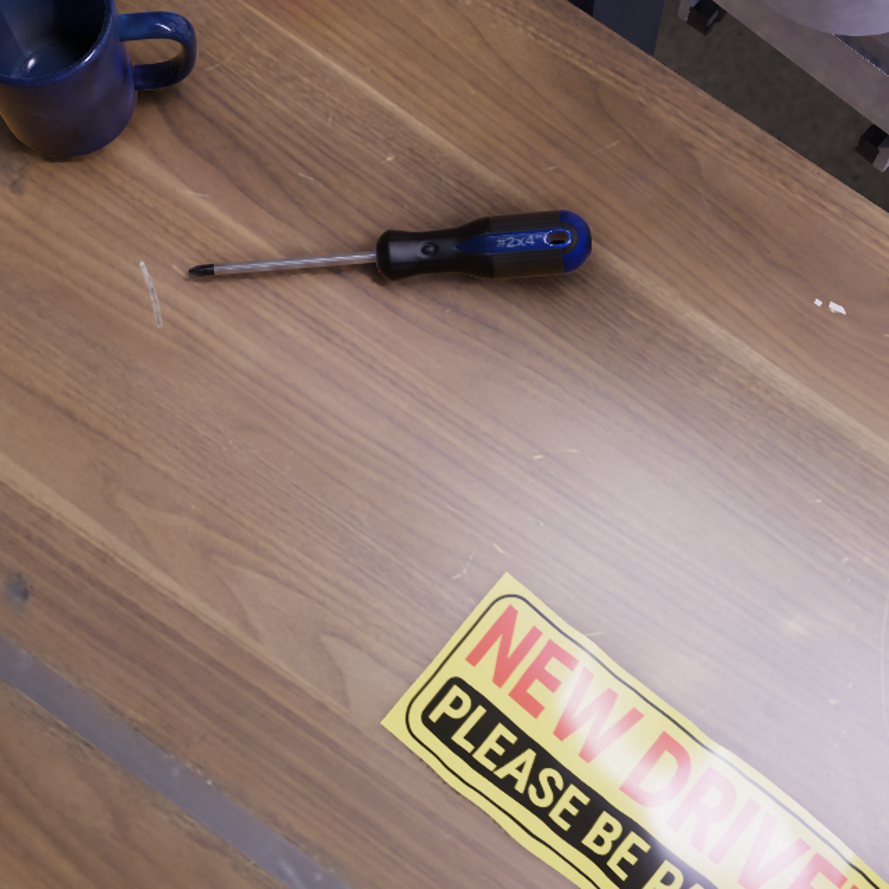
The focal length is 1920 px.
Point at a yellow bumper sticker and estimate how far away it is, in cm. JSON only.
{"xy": [513, 693], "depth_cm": 96.9}
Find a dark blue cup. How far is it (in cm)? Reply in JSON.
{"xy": [56, 52], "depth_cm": 105.8}
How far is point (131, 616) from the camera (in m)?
0.982
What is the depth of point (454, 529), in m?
0.996
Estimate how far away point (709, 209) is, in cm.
104.5
